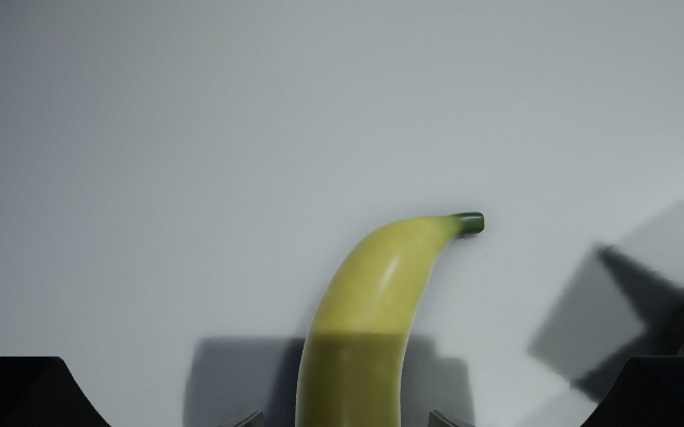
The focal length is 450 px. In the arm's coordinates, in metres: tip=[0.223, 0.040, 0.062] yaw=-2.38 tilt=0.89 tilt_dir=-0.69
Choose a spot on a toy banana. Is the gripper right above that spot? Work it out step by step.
Toy banana: pixel (370, 322)
Going straight down, the gripper lands at: (355, 420)
Error right in the picture ≈ 0.009 m
Error up in the picture ≈ 0.031 m
Picture right, in the arm's axes = (cos(yaw), sin(yaw)) = (cos(-2.38), sin(-2.38)) = (-0.724, -0.690)
Picture up, in the arm's axes = (-sin(yaw), cos(yaw)) = (0.690, -0.724)
Move = error right · picture right + error up · picture up = 0.009 · (-0.724, -0.690) + 0.031 · (0.690, -0.724) = (0.015, -0.029) m
New position = tip + move = (0.223, 0.040) + (0.015, -0.029) = (0.238, 0.011) m
Length of the move = √(0.015² + (-0.029)²) = 0.033 m
Lined up (within 0.02 m)? 0.033 ≥ 0.02, so no
